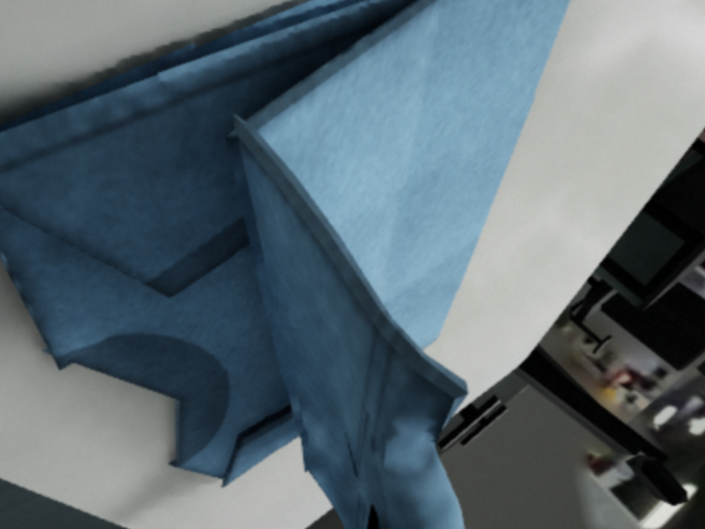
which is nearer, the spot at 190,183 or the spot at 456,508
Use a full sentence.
Between the spot at 190,183 and the spot at 456,508, the one that comes first in depth is the spot at 456,508.
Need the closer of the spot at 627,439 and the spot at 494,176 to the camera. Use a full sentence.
Weighing the spot at 627,439 against the spot at 494,176 for camera distance, the nearer is the spot at 494,176.
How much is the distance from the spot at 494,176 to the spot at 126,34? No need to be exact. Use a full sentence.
The spot at 494,176 and the spot at 126,34 sit about 18 cm from each other.
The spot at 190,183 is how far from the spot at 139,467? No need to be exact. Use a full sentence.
The spot at 190,183 lies at a distance from the spot at 139,467 of about 19 cm.
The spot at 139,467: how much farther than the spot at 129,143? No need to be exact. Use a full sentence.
The additional distance from the camera to the spot at 139,467, beyond the spot at 129,143, is 14 cm.
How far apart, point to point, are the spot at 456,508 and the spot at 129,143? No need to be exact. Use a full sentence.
The direct distance between the spot at 456,508 and the spot at 129,143 works out to 10 cm.
